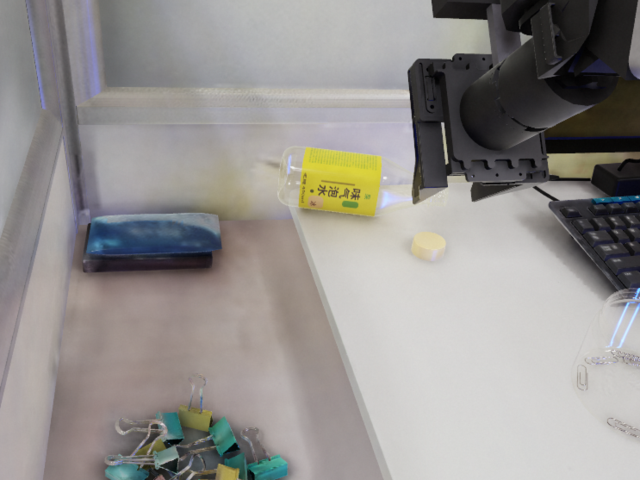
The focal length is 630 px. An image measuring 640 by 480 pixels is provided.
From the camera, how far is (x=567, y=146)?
0.649m

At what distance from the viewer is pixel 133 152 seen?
2.144 ft

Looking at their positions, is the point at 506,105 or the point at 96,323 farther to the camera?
the point at 96,323

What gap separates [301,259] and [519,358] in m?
0.261

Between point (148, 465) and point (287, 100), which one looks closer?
point (148, 465)

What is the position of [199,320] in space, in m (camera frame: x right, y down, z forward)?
(-0.112, 0.074, 0.582)

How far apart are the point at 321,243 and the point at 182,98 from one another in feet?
0.671

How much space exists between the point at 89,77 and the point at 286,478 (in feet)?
1.351

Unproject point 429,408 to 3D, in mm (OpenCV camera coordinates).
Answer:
(79, 121, 452)

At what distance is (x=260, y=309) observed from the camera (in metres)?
0.604

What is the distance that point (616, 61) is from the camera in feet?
0.992

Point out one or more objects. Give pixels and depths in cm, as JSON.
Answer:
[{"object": "green clip", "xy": [225, 439], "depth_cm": 46.7}, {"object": "notebook", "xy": [157, 261], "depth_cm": 62.7}, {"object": "cream round lid", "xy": [434, 249], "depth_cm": 59.8}]

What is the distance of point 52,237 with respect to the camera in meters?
0.521

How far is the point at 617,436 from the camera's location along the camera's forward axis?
0.447 meters

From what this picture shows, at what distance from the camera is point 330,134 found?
693 mm

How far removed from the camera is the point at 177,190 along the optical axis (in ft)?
2.261

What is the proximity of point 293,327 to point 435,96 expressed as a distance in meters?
0.246

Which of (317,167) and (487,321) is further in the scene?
(317,167)
